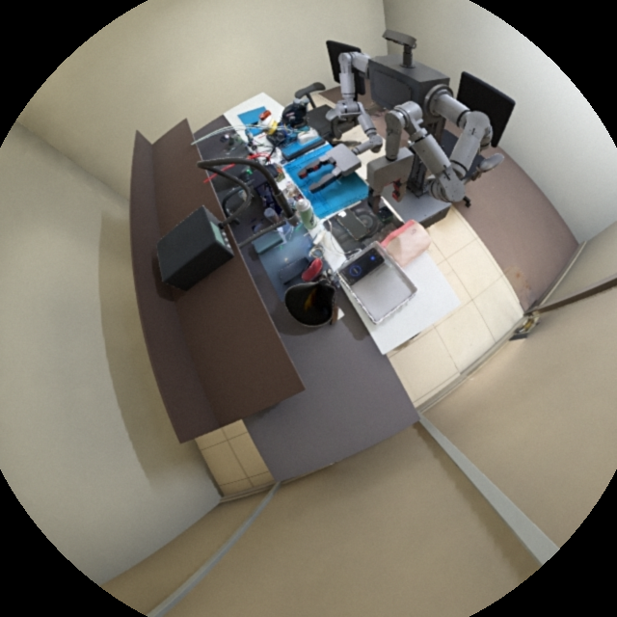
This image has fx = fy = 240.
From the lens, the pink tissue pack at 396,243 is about 90 centimeters away.
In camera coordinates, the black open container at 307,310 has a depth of 95 centimeters.
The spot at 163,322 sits 71 centimeters from the camera.
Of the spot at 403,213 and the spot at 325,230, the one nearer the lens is the spot at 325,230.
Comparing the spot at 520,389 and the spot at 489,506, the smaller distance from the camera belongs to the spot at 489,506.
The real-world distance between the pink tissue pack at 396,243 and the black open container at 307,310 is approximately 45 centimeters.
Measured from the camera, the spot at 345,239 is 105 centimeters away.
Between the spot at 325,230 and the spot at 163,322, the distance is 80 centimeters.
